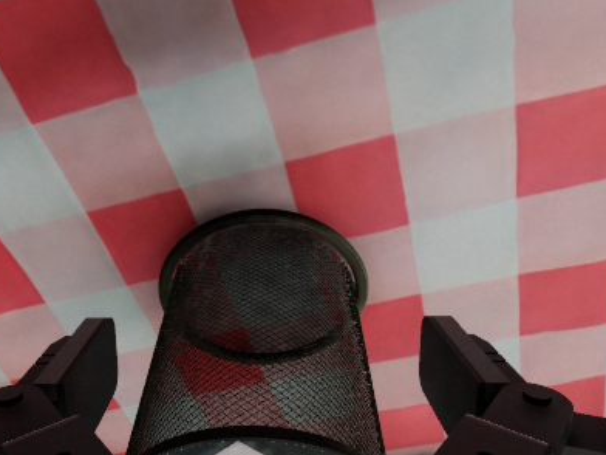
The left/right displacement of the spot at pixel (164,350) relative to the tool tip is 3 cm to the left.
